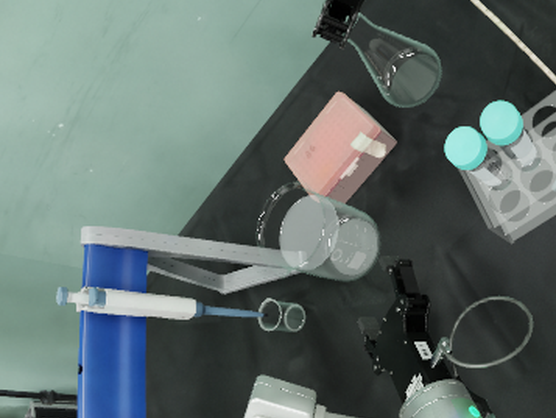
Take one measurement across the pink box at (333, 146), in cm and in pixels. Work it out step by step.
Actual size ≈ 9.5 cm
Edge pixels: (308, 126), (368, 175)
Apparent size = √((368 − 308)² + (175 − 126)²) = 77 px
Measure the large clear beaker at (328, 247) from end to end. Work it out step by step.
Actual size ≈ 13.6 cm
Edge pixels: (260, 213), (369, 269)
Apparent size = √((369 − 260)² + (269 − 213)²) = 123 px
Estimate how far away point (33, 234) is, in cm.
105.3
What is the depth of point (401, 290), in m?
0.403
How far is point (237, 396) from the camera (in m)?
0.642
